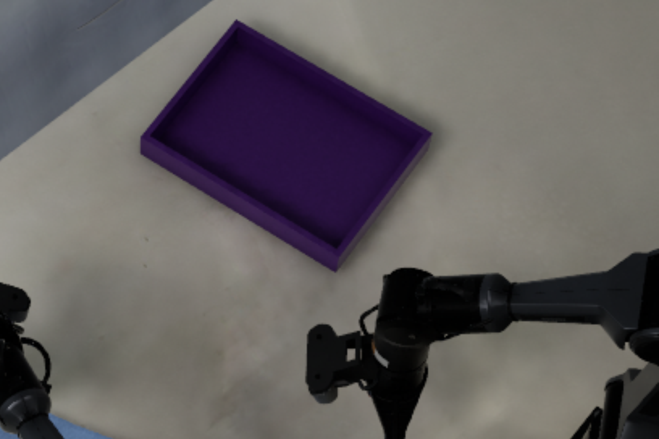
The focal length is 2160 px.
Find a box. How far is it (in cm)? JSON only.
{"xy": [238, 137], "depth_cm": 258.6}
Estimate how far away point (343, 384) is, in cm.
220.2
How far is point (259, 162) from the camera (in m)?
2.57
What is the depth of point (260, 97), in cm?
260.8
